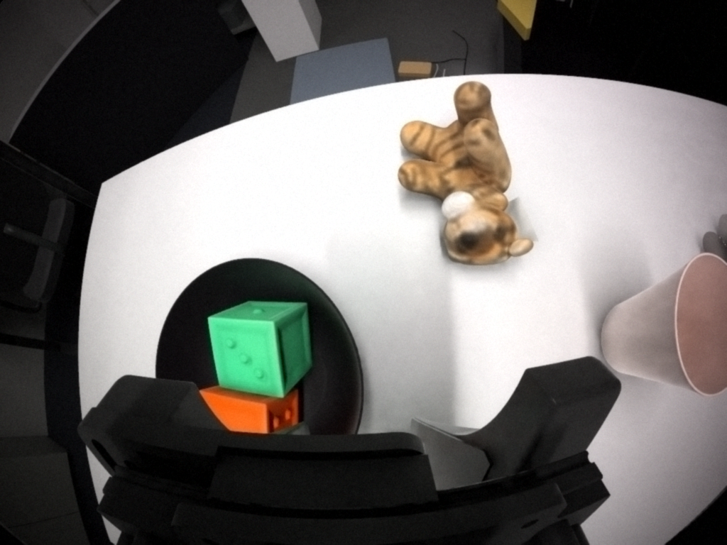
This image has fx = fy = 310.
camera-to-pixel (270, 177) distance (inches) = 12.0
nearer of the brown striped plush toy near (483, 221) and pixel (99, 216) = brown striped plush toy near (483, 221)
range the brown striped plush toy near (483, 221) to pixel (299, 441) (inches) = 7.6
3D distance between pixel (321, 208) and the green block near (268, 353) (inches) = 5.8
